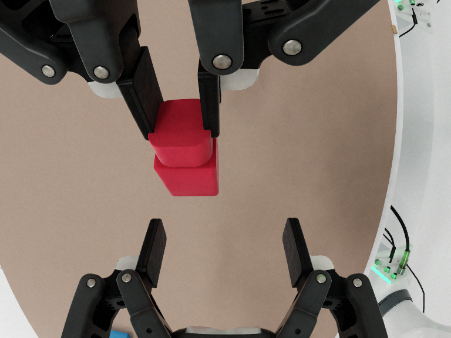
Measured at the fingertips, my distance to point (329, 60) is 246 mm.
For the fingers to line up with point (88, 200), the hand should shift 194 mm left.
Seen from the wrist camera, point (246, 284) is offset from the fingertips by 32 mm right.
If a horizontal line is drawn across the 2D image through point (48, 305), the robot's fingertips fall above it.
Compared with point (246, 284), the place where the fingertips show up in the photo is higher.
